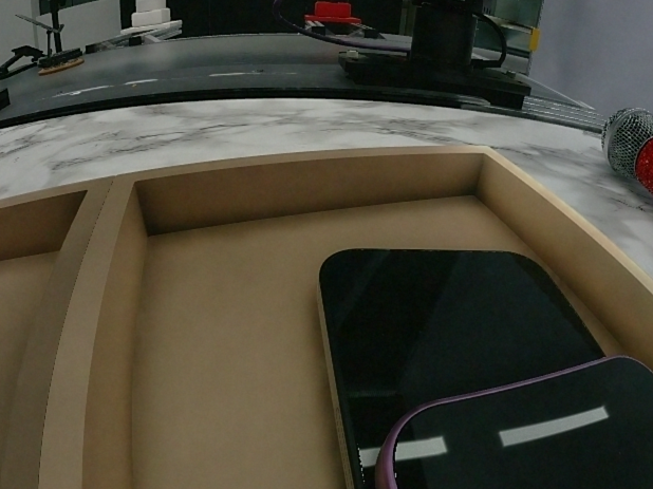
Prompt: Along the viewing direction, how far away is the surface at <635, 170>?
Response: about 18.9 centimetres

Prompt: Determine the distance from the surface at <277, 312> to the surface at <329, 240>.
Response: about 3.5 centimetres

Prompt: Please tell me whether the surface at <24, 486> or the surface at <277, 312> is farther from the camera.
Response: the surface at <277, 312>

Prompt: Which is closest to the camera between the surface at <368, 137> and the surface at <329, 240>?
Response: the surface at <329, 240>

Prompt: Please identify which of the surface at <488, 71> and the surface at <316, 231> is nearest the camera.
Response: the surface at <316, 231>

